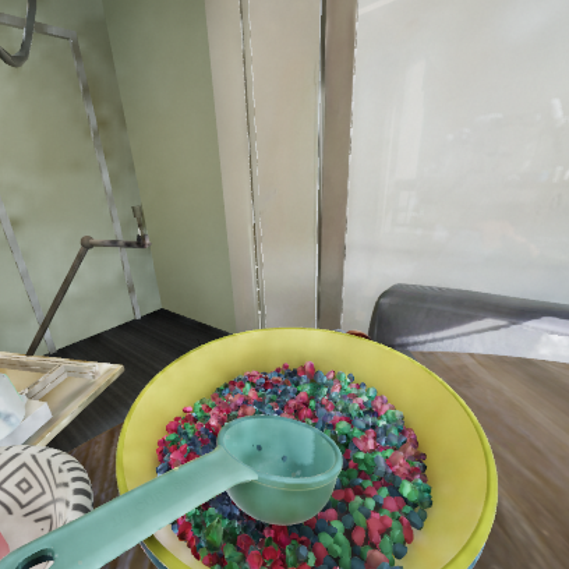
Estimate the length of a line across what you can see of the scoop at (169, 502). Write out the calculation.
Real size ~ 14.2 cm
Endpoints: (0, 559), (338, 447)
Size in pixels = sqrt((338 - 0)**2 + (559 - 447)**2) = 356 px
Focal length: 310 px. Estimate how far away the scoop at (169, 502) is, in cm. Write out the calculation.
Distance = focal length * real size / size in pixels = 310 * 14.2 / 356 = 12.4 cm
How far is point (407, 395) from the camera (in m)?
0.184
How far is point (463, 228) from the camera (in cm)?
129.4
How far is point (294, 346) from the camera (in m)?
0.239
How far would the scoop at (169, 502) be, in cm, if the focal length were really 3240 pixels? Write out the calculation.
Distance = focal length * real size / size in pixels = 3240 * 14.2 / 356 = 129.2 cm
